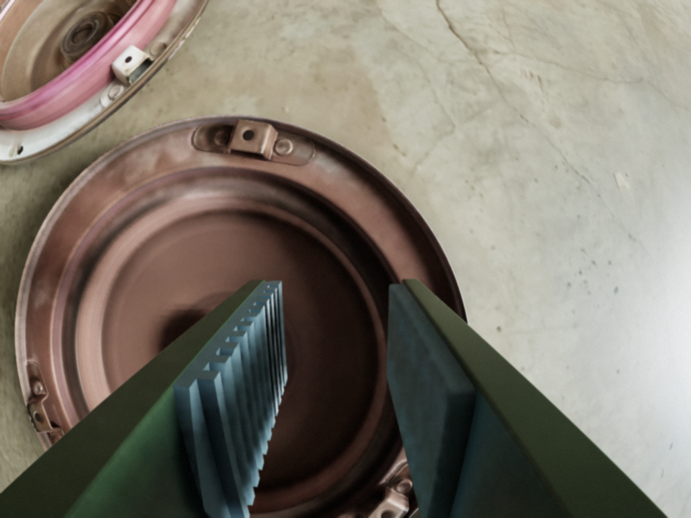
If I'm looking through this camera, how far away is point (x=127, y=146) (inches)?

That's 4.8 inches.

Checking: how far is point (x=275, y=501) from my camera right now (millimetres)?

The depth is 130 millimetres.

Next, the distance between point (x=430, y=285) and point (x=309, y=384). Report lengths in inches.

Just about 2.8 inches.

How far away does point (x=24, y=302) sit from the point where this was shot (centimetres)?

Its depth is about 11.2 centimetres.

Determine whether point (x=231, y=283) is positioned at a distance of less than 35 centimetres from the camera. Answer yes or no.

Yes.

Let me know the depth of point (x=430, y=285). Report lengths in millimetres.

Roughly 127 millimetres from the viewpoint.

